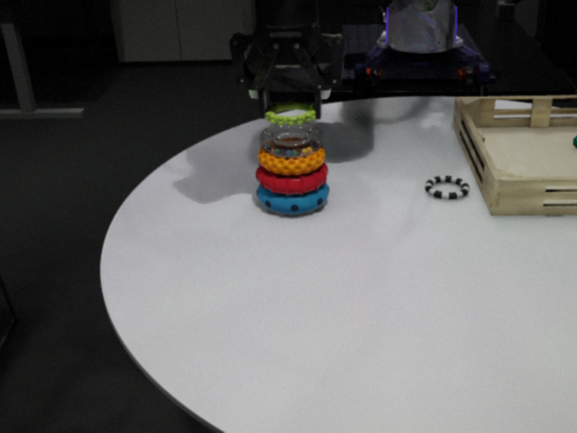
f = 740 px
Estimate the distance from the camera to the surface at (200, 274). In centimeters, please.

85.7

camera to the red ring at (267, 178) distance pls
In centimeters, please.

96.0

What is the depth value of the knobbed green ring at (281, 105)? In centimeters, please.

96.0

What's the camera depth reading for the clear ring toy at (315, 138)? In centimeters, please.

94.6

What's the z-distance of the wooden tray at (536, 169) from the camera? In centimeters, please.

106.7

